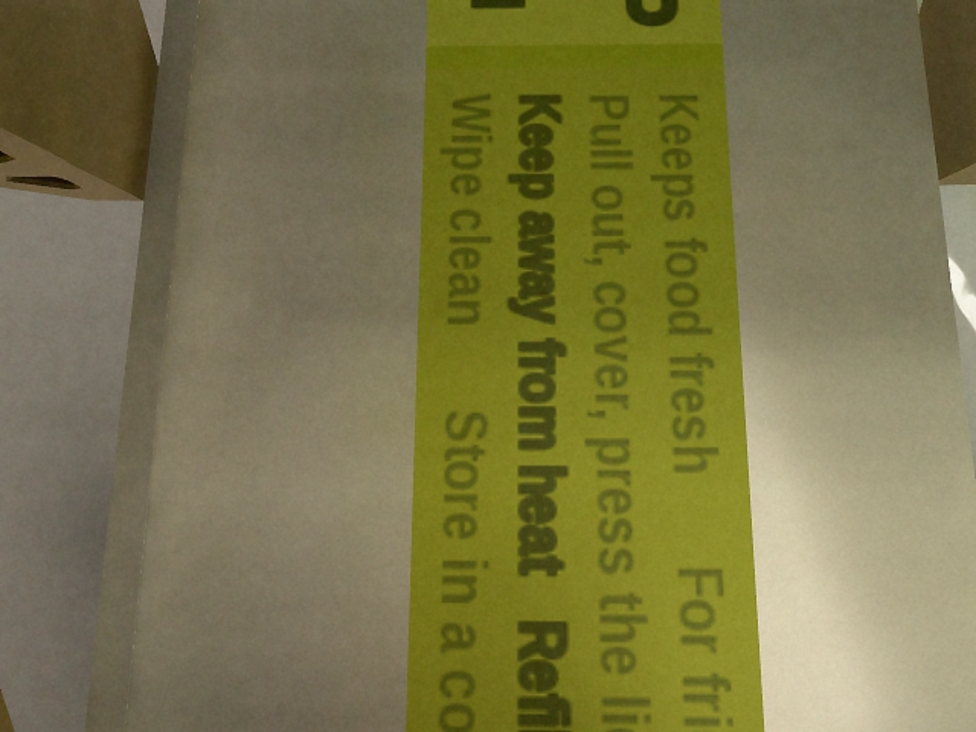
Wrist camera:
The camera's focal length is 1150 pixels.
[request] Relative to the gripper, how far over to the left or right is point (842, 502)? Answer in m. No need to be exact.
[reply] I'd say 0.03 meters to the right.
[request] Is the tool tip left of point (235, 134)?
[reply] No
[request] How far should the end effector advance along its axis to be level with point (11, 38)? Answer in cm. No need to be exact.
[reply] Around 2 centimeters forward.
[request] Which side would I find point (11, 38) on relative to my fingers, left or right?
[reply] Left, that's it.
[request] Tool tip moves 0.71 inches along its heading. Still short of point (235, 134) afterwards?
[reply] Yes
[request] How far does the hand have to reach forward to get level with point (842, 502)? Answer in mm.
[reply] Point (842, 502): 9 millimeters.
